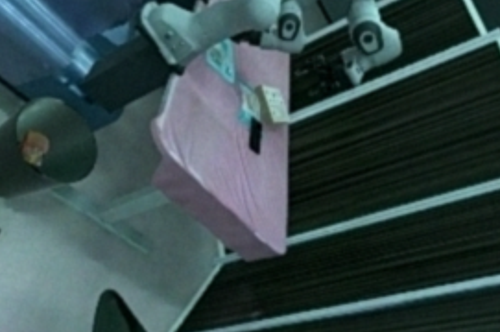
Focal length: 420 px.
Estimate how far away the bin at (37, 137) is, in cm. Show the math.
Real size ~ 26.9 cm
Opposite edges: (5, 120), (62, 186)
Size in the image = sqrt((62 - 5)**2 + (186 - 120)**2) = 87 px
Depth = focal length * real size / size in the image = 420 * 26.9 / 87 = 129.9 cm
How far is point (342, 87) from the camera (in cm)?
274.8
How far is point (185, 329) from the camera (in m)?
1.84
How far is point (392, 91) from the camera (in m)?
2.12
